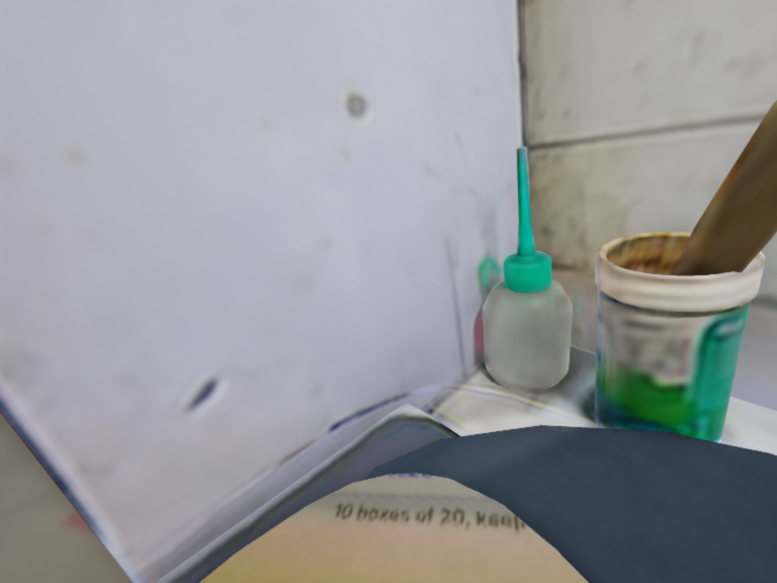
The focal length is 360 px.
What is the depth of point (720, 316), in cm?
11.9
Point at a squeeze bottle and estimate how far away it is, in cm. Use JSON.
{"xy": [540, 341], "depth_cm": 18.4}
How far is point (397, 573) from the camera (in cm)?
10.7
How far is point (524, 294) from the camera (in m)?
0.186
